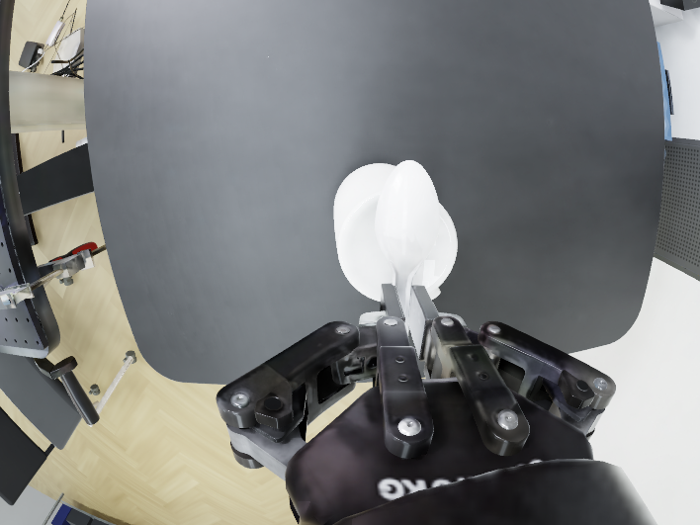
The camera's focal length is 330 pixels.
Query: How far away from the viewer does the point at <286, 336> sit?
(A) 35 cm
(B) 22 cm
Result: (A)
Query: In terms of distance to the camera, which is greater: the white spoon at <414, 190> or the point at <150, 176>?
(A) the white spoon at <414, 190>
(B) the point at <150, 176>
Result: (B)
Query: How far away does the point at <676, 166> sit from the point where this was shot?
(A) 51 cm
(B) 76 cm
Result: (A)
